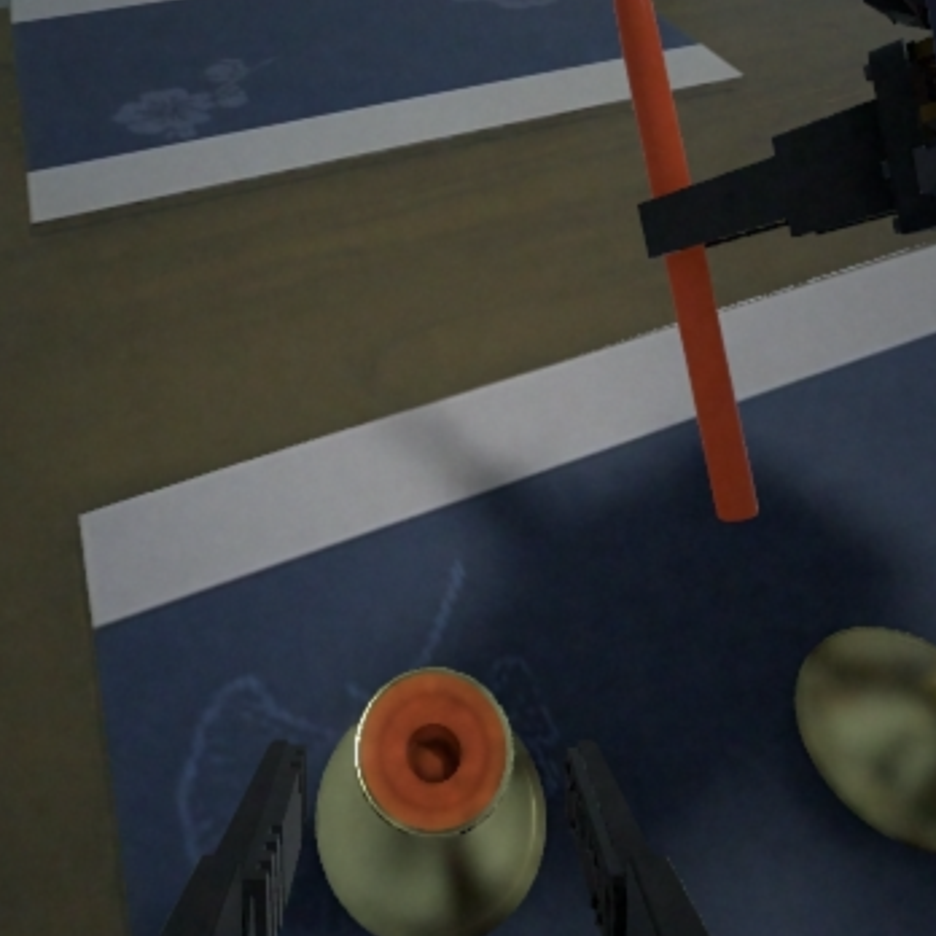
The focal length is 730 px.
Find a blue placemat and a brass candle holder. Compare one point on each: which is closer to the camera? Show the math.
Blue placemat: pixel (154, 92), depth ≈ 47.1 cm
Brass candle holder: pixel (455, 810), depth ≈ 15.3 cm
Depths: 15.3 < 47.1
Answer: brass candle holder
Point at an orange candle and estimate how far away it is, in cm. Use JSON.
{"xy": [708, 353], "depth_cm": 20.9}
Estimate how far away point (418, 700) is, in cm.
16.8
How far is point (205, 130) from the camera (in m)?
0.443
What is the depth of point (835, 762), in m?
0.219
